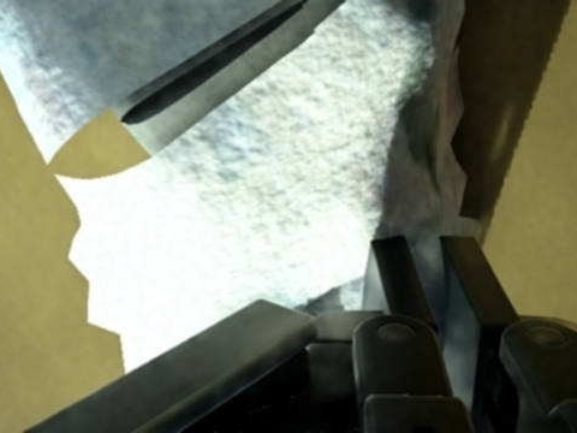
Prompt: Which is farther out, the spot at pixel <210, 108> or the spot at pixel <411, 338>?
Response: The spot at pixel <210, 108>.

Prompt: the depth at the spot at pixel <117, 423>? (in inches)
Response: ~3.9 inches.

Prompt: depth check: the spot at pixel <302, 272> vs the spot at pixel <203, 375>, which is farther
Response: The spot at pixel <302, 272>.

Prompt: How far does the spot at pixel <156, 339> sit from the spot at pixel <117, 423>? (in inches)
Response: ~2.6 inches.

